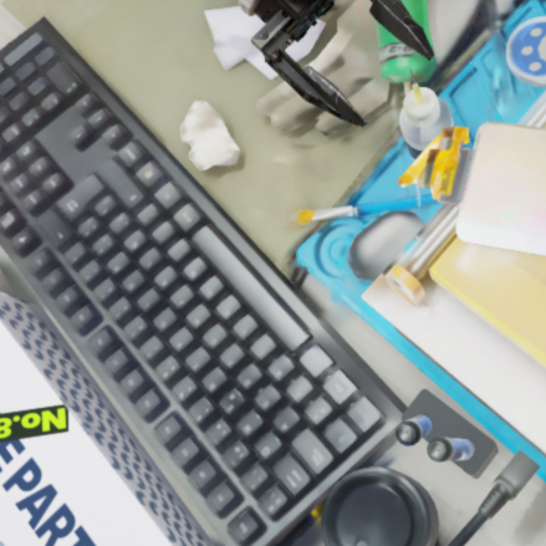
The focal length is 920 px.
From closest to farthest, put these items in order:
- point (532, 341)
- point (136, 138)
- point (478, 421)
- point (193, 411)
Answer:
1. point (532, 341)
2. point (478, 421)
3. point (193, 411)
4. point (136, 138)

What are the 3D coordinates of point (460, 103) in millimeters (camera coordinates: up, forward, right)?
(121, 645, 134)

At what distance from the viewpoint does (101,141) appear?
0.71 m

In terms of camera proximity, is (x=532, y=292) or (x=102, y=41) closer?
(x=532, y=292)

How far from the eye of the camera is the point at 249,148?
27.02 inches

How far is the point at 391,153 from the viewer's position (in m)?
0.65

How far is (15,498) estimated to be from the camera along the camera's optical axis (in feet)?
1.87

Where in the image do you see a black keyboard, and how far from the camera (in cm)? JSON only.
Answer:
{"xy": [259, 435], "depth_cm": 60.0}

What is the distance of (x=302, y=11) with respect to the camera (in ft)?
1.86

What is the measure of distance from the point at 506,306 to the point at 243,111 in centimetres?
30.1

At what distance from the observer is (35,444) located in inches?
22.74

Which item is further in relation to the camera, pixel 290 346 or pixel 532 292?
pixel 290 346

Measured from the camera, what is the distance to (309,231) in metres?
0.65

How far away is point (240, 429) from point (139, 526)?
94 millimetres

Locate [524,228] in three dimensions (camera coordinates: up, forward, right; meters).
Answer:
(0.024, 0.483, 0.135)

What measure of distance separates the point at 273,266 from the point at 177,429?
12.9 centimetres

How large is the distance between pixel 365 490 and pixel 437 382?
3.49 inches

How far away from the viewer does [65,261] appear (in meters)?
0.68
